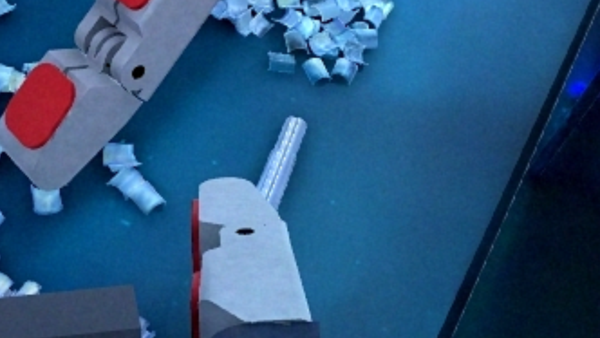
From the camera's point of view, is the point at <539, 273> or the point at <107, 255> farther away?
That's the point at <539, 273>.
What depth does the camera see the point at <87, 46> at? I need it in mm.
I'd estimate 439 mm.
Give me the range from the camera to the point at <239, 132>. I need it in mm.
Close to 516 mm.
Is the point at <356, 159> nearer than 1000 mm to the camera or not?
Yes
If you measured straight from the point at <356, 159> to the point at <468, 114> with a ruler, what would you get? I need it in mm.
Straight line: 73 mm.
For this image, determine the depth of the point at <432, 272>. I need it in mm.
498 mm or so.
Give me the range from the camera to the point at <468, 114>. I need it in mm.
Estimated at 562 mm.
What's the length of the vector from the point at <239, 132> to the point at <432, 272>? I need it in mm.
Looks like 109 mm.
